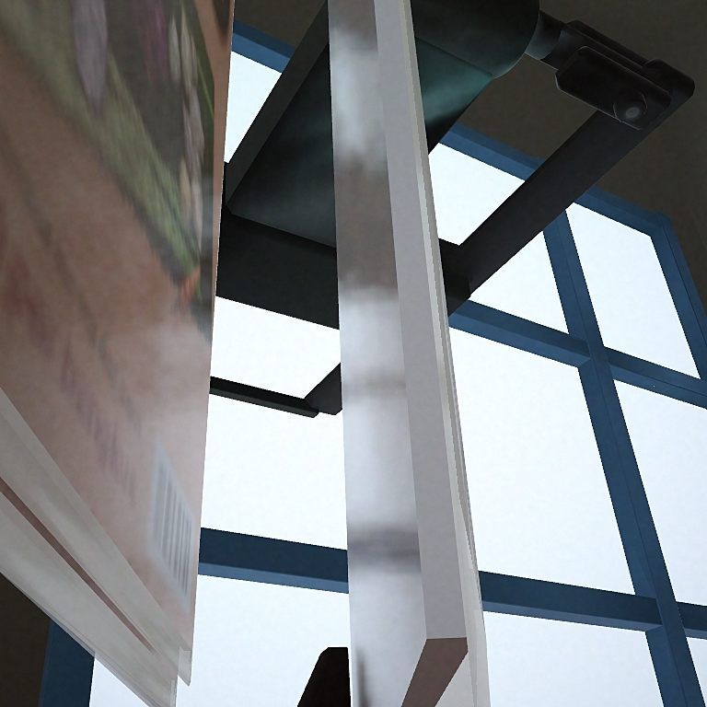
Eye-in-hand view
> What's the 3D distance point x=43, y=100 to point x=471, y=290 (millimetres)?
Approximately 444 mm
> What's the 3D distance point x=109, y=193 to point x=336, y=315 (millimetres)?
Approximately 400 mm
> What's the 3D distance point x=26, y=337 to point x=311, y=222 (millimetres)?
Approximately 367 mm
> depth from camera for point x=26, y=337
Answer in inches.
Approximately 2.5 in
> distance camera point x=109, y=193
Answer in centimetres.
Approximately 8.7 cm
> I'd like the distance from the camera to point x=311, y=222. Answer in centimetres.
Approximately 42.4 cm
